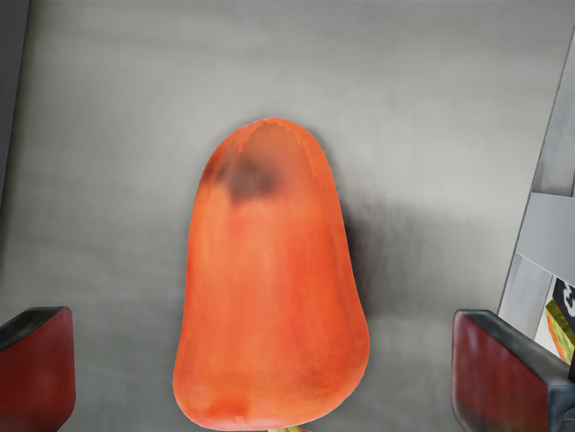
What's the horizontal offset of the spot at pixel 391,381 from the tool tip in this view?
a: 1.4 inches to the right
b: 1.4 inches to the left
a: 1.4 inches to the right

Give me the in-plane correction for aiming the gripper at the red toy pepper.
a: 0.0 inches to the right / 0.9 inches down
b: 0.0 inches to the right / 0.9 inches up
b: 0.0 inches to the right / 0.9 inches up

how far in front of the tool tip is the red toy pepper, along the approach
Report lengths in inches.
0.3 inches

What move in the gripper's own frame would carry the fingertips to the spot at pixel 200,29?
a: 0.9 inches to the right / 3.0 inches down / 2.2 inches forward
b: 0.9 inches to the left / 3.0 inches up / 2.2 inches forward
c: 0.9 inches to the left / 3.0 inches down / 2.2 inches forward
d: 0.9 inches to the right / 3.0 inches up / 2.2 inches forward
b: 0.9 inches to the left / 3.0 inches up / 2.2 inches forward

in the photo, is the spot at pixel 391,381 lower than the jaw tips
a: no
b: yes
b: yes

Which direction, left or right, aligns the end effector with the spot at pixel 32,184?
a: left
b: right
a: left

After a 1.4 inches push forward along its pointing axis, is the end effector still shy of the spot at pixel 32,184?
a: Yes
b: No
a: Yes

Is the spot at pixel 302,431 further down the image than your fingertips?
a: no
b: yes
b: yes

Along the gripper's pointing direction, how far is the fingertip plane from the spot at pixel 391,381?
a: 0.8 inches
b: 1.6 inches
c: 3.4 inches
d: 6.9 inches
b: 1.6 inches

